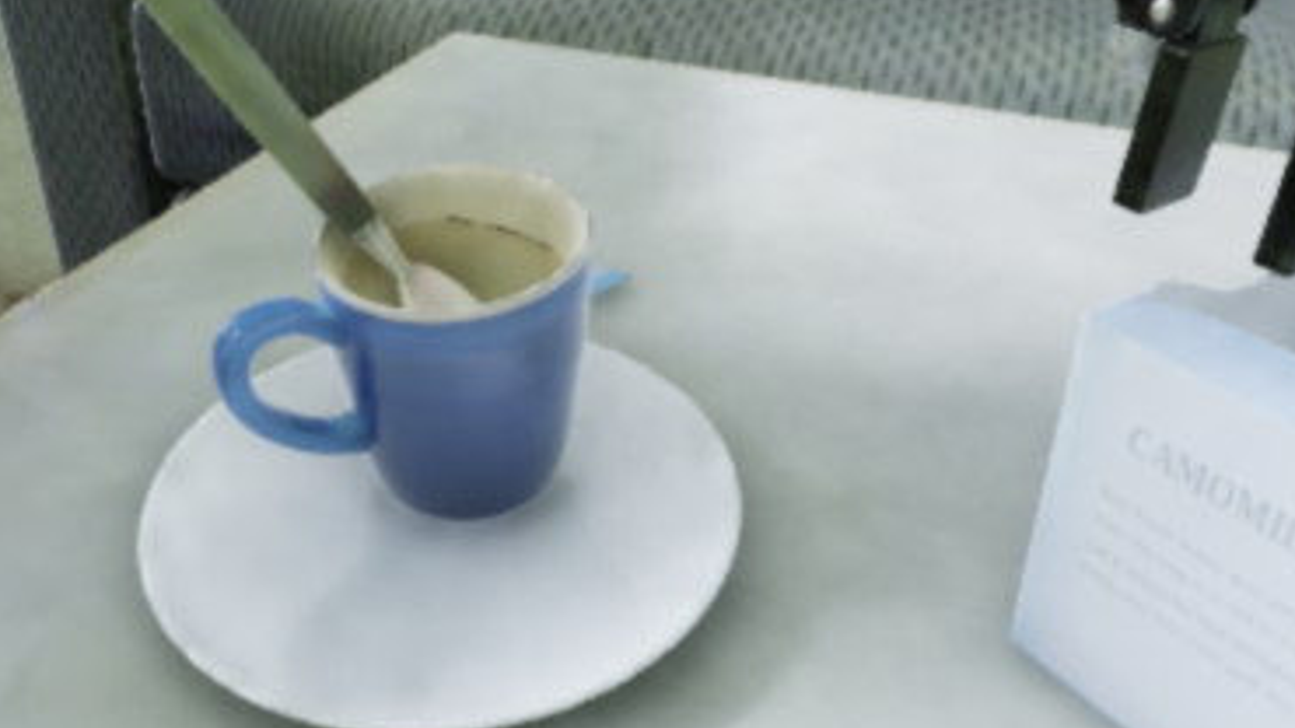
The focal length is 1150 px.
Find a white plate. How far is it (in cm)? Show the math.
Pixel: (337, 638)
Endpoints: (147, 598), (737, 502)
Size in the image = sqrt((737 - 147)^2 + (598 - 502)^2) = 598 px
Real size ≈ 13.4 cm
Depth = focal length * real size / size in the image = 1150 * 13.4 / 598 = 25.8 cm
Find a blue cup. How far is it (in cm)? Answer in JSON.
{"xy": [519, 362], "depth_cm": 24.7}
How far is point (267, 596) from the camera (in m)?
0.256
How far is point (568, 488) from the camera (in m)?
0.290
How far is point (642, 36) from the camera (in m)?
0.677
